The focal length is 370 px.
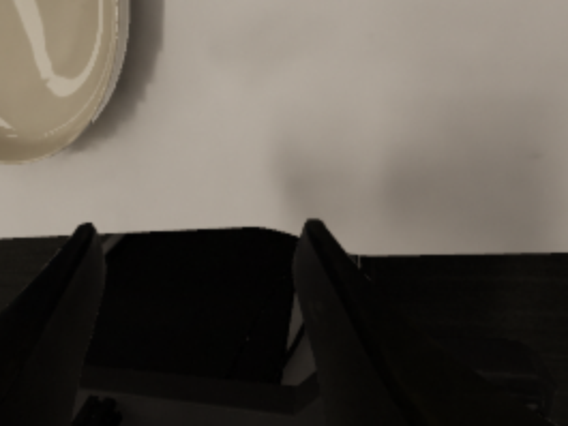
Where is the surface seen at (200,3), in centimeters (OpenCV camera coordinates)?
(-4.9, -11.7, 20.0)

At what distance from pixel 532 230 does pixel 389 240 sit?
71 mm

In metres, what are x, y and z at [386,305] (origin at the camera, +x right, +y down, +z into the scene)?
(0.020, 0.020, 0.089)

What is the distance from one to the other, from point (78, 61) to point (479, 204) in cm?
25.3

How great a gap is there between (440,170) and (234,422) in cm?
25.8

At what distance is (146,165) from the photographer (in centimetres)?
24.5

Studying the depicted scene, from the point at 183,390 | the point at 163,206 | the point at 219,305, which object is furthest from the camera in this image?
the point at 219,305

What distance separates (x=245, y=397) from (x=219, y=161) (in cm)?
21.2

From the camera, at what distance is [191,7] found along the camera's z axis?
201 millimetres

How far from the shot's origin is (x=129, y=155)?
0.798 ft

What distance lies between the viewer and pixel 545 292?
3.655ft

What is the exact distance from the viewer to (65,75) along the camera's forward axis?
21.8 cm

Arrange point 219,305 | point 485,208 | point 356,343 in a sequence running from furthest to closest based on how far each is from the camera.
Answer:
point 219,305
point 485,208
point 356,343

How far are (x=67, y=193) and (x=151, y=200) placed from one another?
2.86 inches

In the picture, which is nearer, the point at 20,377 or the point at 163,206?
the point at 20,377

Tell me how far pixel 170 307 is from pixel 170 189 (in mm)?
312

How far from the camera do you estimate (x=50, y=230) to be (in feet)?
0.918

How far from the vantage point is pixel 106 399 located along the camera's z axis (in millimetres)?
331

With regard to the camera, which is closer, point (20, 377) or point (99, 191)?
point (20, 377)

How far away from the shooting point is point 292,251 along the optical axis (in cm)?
61.9

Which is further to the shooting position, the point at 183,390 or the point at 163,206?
the point at 183,390

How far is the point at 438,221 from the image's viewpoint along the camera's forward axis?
244 millimetres

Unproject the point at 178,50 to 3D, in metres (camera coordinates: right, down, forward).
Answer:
(-0.065, -0.097, 0.211)
